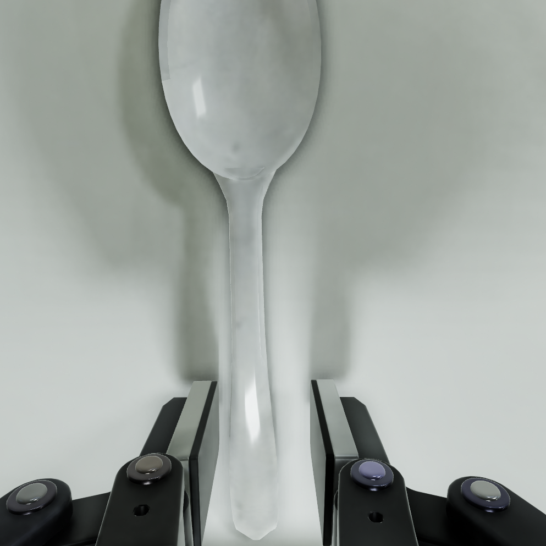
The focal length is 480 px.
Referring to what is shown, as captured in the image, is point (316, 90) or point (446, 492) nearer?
point (316, 90)

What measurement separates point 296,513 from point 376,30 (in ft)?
0.46

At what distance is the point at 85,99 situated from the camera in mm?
121

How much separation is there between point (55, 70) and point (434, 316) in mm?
119

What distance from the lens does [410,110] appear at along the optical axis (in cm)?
12.3

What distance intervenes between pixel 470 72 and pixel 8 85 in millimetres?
116

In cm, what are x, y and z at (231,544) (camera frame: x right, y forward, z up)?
(-1.3, 15.3, -8.6)

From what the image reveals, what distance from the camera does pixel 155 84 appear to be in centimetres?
12.0

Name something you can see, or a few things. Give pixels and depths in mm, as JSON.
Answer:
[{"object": "white plastic spoon", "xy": [209, 71], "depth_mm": 117}]

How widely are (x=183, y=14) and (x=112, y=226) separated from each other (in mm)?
55

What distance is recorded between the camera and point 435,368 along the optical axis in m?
0.14

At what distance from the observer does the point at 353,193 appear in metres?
0.13

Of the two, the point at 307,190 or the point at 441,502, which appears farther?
the point at 307,190

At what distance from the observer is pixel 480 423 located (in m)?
0.14

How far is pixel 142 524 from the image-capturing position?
7.4cm

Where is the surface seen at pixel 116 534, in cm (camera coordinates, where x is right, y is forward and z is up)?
(-2.3, 7.2, -3.9)

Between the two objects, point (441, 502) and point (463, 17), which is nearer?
point (441, 502)

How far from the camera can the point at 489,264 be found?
0.13 meters
